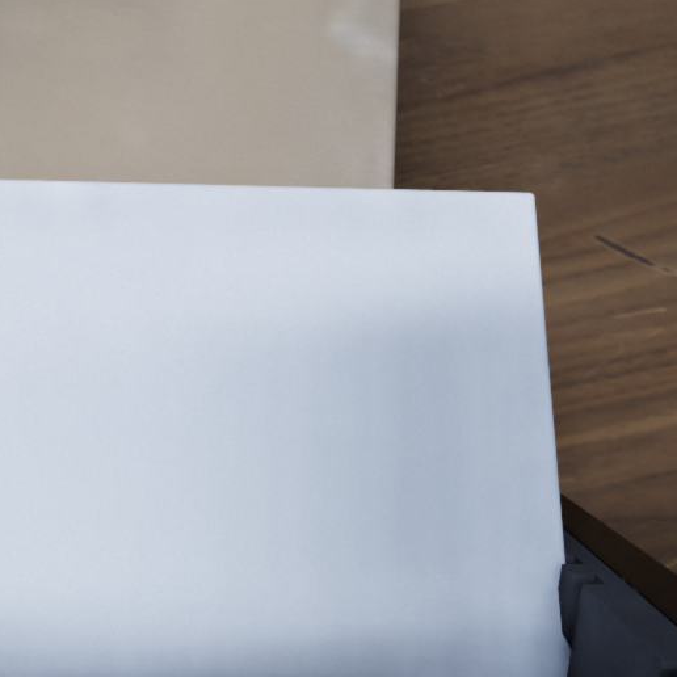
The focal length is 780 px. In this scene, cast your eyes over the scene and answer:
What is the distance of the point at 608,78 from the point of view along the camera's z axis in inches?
12.87

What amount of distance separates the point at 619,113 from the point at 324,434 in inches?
11.09

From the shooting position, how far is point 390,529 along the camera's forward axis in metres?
0.070

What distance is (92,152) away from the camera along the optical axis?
6.03 inches

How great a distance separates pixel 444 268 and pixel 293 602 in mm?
36

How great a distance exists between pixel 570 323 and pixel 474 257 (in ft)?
0.697

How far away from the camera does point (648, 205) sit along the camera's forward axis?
12.12 inches

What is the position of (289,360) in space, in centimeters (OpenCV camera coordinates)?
(-0.5, 0.3, 7.5)

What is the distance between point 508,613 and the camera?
69mm

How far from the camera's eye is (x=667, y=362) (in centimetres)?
28.5

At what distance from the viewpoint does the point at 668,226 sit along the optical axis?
30.6cm

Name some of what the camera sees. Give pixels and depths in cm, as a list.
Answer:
- white block (61, 661): 6.0 cm

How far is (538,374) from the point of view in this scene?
0.257 ft

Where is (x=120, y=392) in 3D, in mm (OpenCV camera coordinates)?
(-20, 5, 71)

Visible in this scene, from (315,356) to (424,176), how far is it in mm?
232
